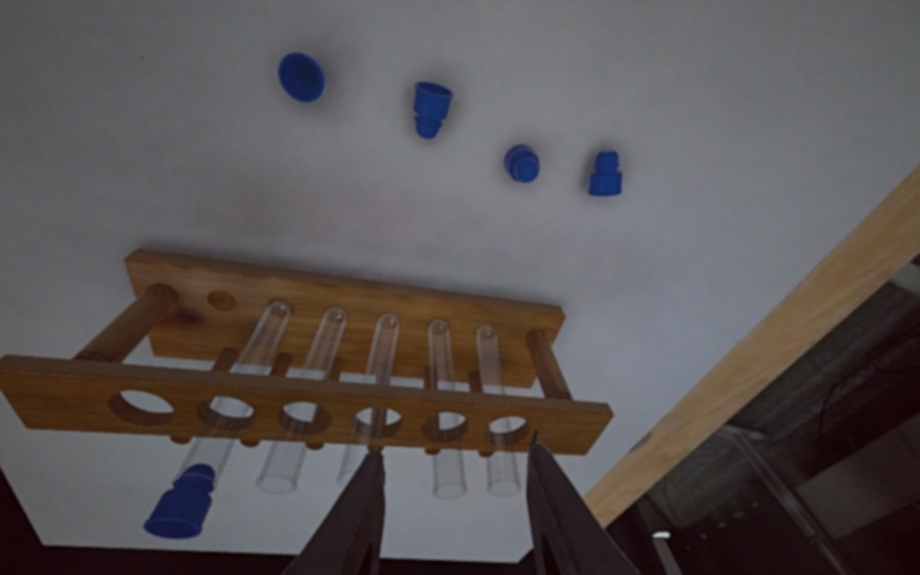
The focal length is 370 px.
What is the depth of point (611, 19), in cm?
15.2
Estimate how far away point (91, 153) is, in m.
0.163
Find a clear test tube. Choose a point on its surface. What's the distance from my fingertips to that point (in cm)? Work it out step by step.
Where the fingertips would meet: pixel (456, 461), depth ≈ 9.9 cm
Clear test tube: pixel (291, 452), depth ≈ 13.8 cm
Forward = object depth − fingertip depth = 13.8 − 9.9 = 3.9 cm
Right of the fingertips ≈ -6.3 cm
Down from the fingertips ≈ 1.5 cm
Total distance = √(forward² + right² + down²) = √(3.9² + (-6.3)² + 1.5²) = 7.6 cm
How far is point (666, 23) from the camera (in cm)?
15.5
